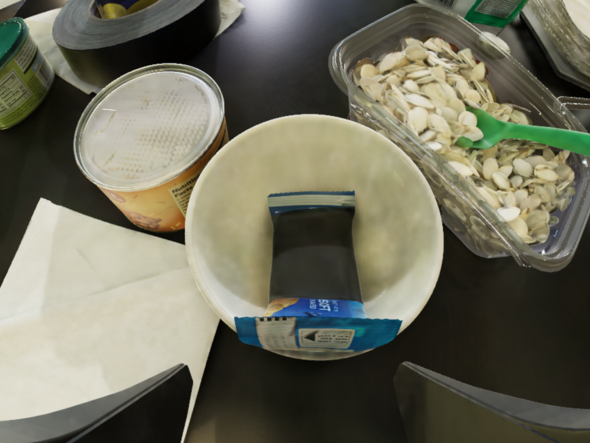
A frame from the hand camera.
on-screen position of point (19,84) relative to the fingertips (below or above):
Above
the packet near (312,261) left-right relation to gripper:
Right
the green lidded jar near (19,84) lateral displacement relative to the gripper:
Left 22.7 centimetres
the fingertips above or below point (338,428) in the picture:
Above
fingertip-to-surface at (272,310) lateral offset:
Left 0.8 centimetres
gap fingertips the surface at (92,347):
13.8 centimetres
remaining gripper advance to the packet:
6.2 centimetres
